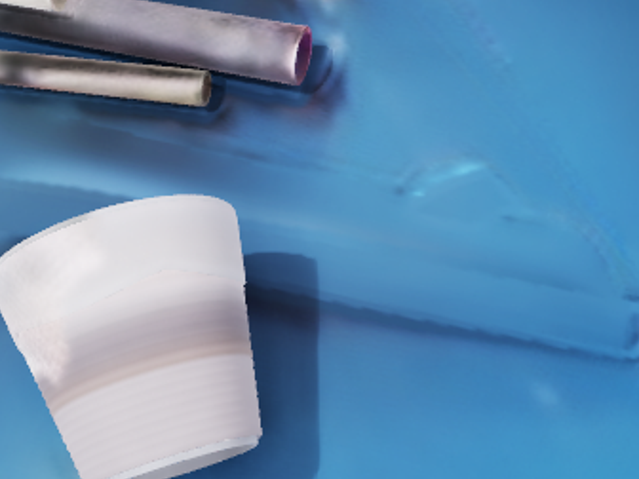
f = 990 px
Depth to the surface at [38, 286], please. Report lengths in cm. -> Its depth is about 26.8 cm.
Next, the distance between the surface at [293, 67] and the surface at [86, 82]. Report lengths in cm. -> approx 8.0 cm
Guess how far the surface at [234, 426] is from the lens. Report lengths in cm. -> About 27.3 cm.
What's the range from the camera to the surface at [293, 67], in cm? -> Depth: 35.3 cm.
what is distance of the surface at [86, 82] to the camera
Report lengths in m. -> Around 0.367 m.
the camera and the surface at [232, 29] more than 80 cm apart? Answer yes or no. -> No.
